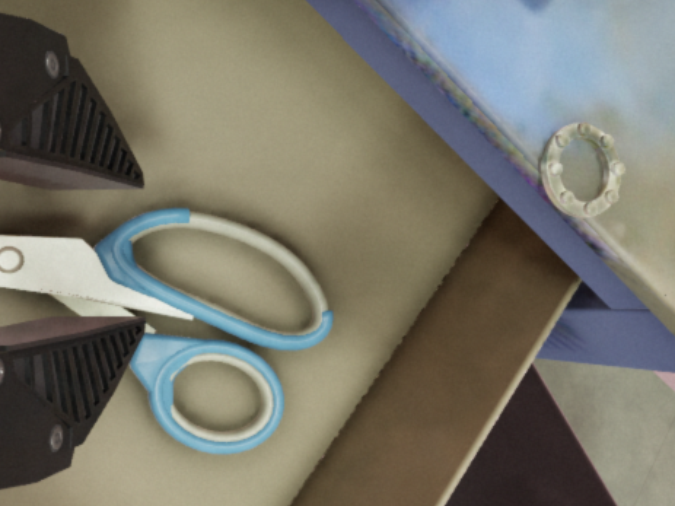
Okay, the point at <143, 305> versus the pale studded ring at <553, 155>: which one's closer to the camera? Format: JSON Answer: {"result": "pale studded ring at <553, 155>"}
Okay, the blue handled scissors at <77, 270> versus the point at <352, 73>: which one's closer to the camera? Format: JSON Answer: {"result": "blue handled scissors at <77, 270>"}
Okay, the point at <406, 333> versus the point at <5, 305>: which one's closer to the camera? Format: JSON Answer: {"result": "point at <5, 305>"}
